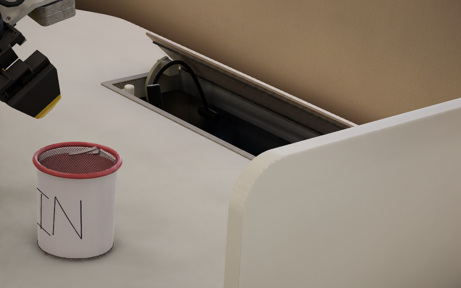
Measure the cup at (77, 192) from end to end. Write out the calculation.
Actual size ≈ 12.8 cm
Edge pixels: (77, 141), (77, 259)
Size in pixels = 259 − 141 = 118 px
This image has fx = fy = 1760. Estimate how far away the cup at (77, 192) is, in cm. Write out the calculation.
Depth = focal length × actual size / size in pixels = 1760 × 12.8 / 118 = 190.9 cm
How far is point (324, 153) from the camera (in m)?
1.551
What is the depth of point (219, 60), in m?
2.449
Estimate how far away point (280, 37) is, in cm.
233.7
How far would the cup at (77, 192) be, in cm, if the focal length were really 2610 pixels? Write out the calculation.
Depth = focal length × actual size / size in pixels = 2610 × 12.8 / 118 = 283.1 cm
